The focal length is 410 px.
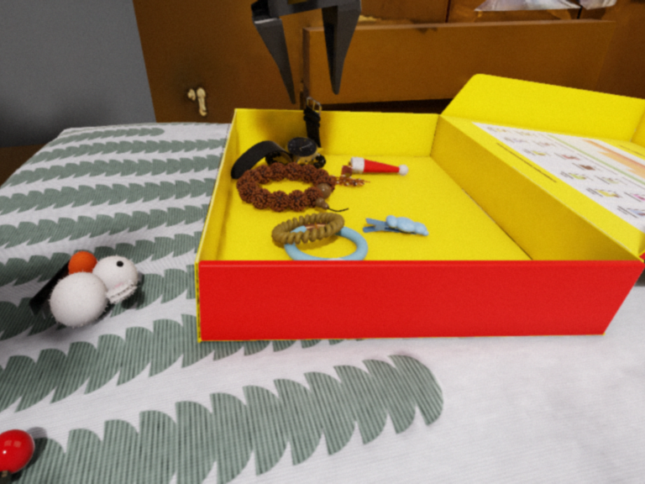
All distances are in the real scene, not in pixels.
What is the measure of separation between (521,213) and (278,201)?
0.211 m

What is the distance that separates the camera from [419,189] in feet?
1.521

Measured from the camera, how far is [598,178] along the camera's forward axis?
15.51 inches

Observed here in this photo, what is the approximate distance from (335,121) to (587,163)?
0.275 meters

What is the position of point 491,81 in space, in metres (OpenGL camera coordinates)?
(0.206, 0.196, -0.522)

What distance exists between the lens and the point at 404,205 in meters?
0.425

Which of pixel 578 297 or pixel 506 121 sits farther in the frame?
pixel 506 121

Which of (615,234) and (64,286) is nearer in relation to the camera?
(64,286)

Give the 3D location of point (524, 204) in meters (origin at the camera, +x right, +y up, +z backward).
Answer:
(0.169, 0.031, -0.361)

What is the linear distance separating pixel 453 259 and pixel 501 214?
0.088 metres

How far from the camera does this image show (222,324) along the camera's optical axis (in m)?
0.238

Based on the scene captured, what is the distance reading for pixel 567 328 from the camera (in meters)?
0.272

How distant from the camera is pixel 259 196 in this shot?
0.380 m

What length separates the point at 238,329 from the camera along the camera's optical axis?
242 millimetres

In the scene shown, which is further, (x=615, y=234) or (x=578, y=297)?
(x=615, y=234)

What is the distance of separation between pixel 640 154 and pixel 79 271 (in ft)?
2.012

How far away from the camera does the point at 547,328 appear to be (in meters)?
0.270
